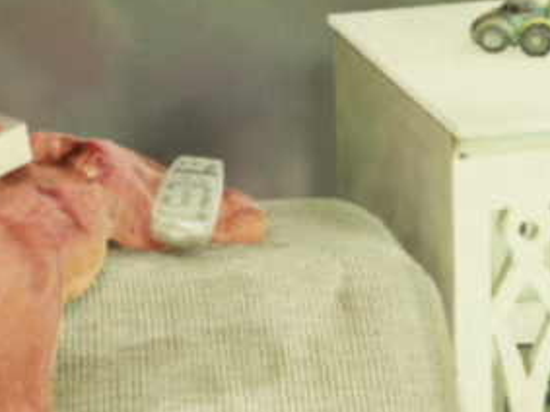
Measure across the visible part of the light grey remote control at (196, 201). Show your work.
Physical size ≈ 4.8 cm
Edge pixels: (156, 194), (219, 206)
Apparent size = √((219 - 156)² + (206 - 194)²) = 64 px
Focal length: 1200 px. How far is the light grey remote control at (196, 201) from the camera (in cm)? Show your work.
Distance from the camera = focal length × physical size / apparent size = 1200 × 4.8 / 64 = 90.0 cm
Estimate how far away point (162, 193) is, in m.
0.891
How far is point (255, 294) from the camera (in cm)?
81.9
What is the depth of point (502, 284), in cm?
94.6
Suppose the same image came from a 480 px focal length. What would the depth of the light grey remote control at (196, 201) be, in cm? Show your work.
Distance from the camera = focal length × physical size / apparent size = 480 × 4.8 / 64 = 36.0 cm
